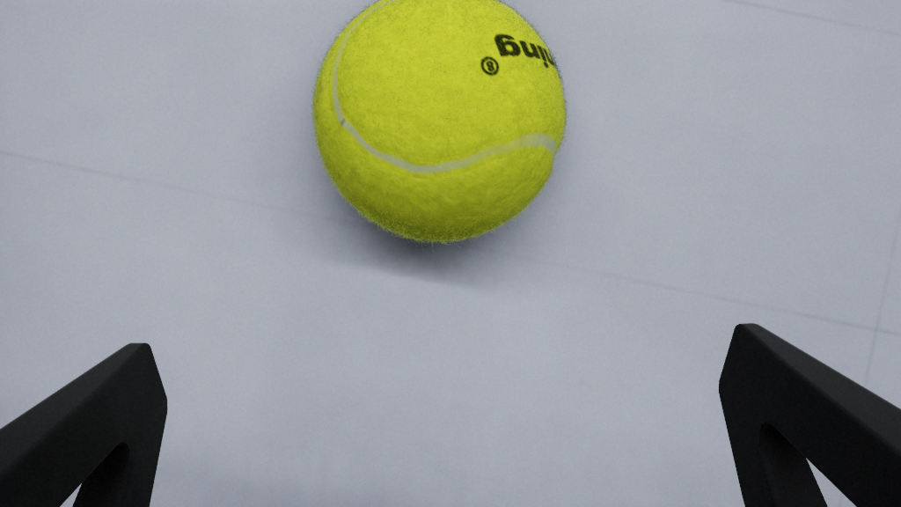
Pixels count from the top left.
Input: Tell me whether pixel (760, 256) or pixel (518, 393) is closer to the end effector's fingertips.
a: pixel (760, 256) b: pixel (518, 393)
Output: b
Input: Forward distance along the approach axis, fingertips to pixel (98, 176)?
a: 5 in b: 3 in
Output: a
Input: How far does pixel (98, 176) sit to either side of the jaws?
a: 4 in left b: 4 in right
Output: a
